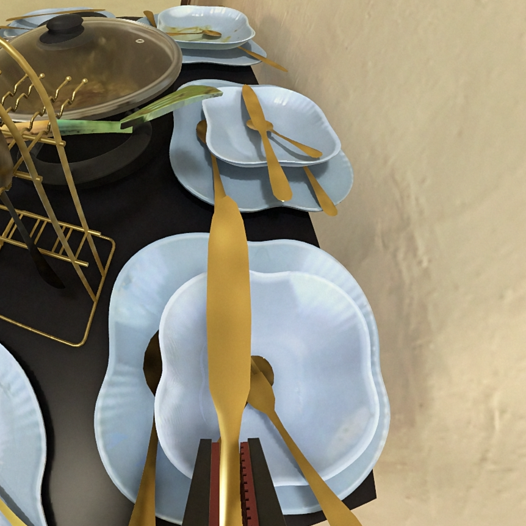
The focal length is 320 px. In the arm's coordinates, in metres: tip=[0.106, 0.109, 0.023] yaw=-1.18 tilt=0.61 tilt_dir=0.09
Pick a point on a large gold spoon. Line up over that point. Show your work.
Large gold spoon: pixel (141, 515)
Going straight down, the gripper lands at: (194, 442)
Offset right in the picture ≈ -0.037 m
Offset up in the picture ≈ -0.059 m
Picture right, in the arm's axes = (cos(yaw), sin(yaw)) = (cos(-1.18), sin(-1.18)) = (0.381, -0.925)
Picture up, in the arm's axes = (-sin(yaw), cos(yaw)) = (0.925, 0.381)
Move = offset right · picture right + offset up · picture up = -0.037 · (0.381, -0.925) + (-0.059) · (0.925, 0.381) = (-0.069, 0.012) m
New position = tip + move = (0.106, 0.109) + (-0.069, 0.012) = (0.037, 0.121) m
Distance to move = √((-0.069)² + 0.012²) = 0.070 m
Already lined up (within 0.02 m)? 0.070 ≥ 0.02, so no
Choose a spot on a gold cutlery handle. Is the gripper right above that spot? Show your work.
Gold cutlery handle: pixel (318, 190)
Going straight down, the gripper lands at: (194, 442)
Offset right in the picture ≈ 0.140 m
Offset up in the picture ≈ 0.262 m
Picture right, in the arm's axes = (cos(yaw), sin(yaw)) = (cos(-1.18), sin(-1.18)) = (0.381, -0.925)
Picture up, in the arm's axes = (-sin(yaw), cos(yaw)) = (0.925, 0.381)
Move = offset right · picture right + offset up · picture up = 0.140 · (0.381, -0.925) + 0.262 · (0.925, 0.381) = (0.296, -0.030) m
New position = tip + move = (0.106, 0.109) + (0.296, -0.030) = (0.402, 0.079) m
Distance to move = √(0.296² + (-0.030)²) = 0.298 m
Lined up (within 0.02 m)? 0.298 ≥ 0.02, so no
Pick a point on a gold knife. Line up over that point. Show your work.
Gold knife: pixel (254, 107)
Going straight down, the gripper lands at: (194, 442)
Offset right in the picture ≈ 0.063 m
Offset up in the picture ≈ 0.374 m
Picture right, in the arm's axes = (cos(yaw), sin(yaw)) = (cos(-1.18), sin(-1.18)) = (0.381, -0.925)
Picture up, in the arm's axes = (-sin(yaw), cos(yaw)) = (0.925, 0.381)
Move = offset right · picture right + offset up · picture up = 0.063 · (0.381, -0.925) + 0.374 · (0.925, 0.381) = (0.370, 0.084) m
New position = tip + move = (0.106, 0.109) + (0.370, 0.084) = (0.476, 0.193) m
Distance to move = √(0.370² + 0.084²) = 0.379 m
Already lined up (within 0.02 m)? 0.379 ≥ 0.02, so no
